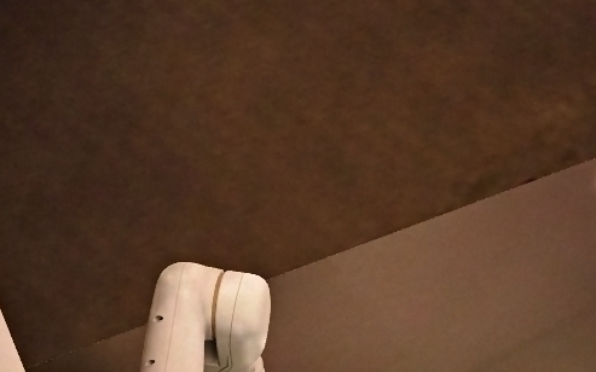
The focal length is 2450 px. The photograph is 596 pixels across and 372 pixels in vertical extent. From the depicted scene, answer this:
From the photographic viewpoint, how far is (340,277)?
3.119 m

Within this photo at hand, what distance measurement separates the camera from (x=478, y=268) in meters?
3.130

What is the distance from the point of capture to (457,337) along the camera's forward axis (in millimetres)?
3048

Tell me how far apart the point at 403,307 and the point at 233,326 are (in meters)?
0.522

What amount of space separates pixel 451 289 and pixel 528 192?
20.4cm

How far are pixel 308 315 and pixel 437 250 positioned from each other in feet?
0.657

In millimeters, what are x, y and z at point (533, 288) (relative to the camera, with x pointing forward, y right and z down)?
(3108, 299, 130)

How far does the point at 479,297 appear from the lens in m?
3.095

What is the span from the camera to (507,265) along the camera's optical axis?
313.5cm

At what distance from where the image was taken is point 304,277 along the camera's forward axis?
3.118 metres

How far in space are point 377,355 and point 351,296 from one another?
4.06 inches

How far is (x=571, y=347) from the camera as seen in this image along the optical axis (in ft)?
9.968

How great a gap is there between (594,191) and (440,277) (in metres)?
0.260

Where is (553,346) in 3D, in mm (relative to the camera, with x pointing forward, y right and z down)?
(3039, 316, 199)

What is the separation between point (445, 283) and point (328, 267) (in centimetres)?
15.1

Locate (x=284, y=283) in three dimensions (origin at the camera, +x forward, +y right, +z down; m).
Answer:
(3.111, -0.017, 0.124)

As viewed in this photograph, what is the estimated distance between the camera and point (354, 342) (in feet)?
9.980

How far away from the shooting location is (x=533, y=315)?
307.4cm
